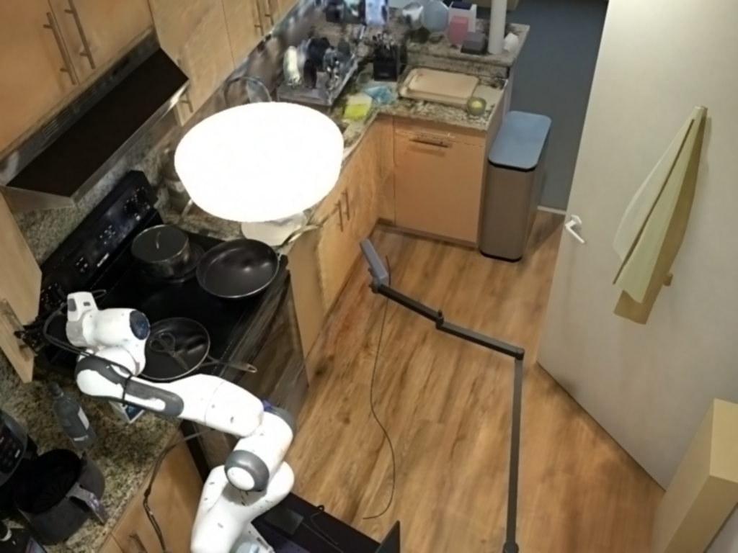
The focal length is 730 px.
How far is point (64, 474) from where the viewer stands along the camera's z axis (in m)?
2.31

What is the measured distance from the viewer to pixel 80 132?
210.1cm

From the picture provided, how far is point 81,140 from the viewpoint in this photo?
208.6 centimetres

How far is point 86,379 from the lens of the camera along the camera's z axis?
1.62 metres

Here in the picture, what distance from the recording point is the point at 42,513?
2.07 meters

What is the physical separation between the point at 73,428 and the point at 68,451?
0.10 metres

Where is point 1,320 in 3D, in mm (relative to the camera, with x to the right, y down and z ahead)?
(-878, 104, 1751)

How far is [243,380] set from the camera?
2.77 metres

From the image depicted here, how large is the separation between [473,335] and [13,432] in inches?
54.30

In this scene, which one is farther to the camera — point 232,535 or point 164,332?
point 164,332

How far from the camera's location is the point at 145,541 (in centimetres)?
252.1

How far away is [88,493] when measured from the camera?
2107 mm

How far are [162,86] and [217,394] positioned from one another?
113.8cm

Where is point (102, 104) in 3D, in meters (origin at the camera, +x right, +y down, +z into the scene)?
(-0.795, -0.513, 2.186)

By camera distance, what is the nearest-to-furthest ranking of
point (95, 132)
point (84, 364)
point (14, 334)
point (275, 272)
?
point (84, 364) < point (14, 334) < point (95, 132) < point (275, 272)

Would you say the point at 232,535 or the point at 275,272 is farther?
the point at 275,272

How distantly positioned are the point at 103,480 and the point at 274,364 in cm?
93.2
